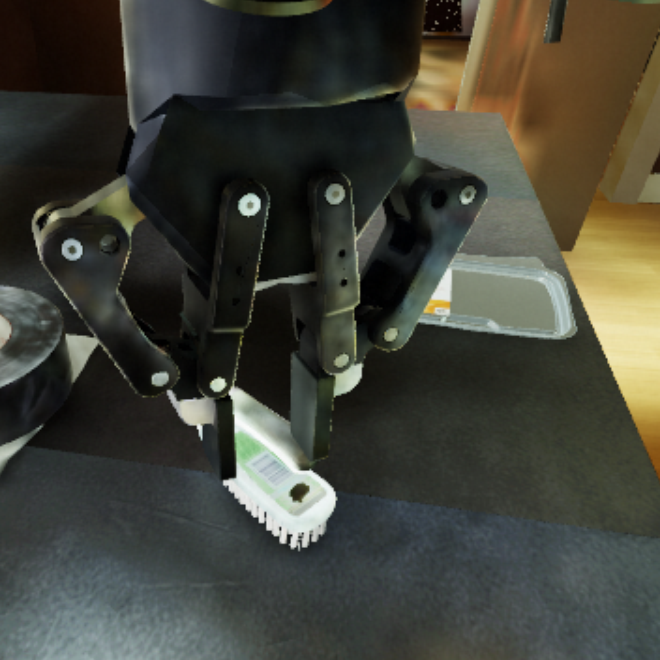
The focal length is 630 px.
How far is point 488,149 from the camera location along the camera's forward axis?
3.265ft

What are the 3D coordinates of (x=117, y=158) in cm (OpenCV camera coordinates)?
(-30.9, -23.4, 88.3)

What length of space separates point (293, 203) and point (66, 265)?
2.57 inches

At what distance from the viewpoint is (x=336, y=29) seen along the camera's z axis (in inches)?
5.58

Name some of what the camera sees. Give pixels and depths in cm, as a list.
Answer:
- black tape roll (17, 342): 41.8 cm

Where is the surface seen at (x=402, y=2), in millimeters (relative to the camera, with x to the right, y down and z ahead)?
(12, -67, 149)

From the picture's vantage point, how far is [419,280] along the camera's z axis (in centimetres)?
21.4

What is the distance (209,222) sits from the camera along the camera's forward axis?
17.4cm

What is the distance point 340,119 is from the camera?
0.588ft

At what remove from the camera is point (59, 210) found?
16.6 cm

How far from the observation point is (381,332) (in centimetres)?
21.8

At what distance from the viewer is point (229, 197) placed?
16.8cm

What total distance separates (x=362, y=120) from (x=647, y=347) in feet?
6.63
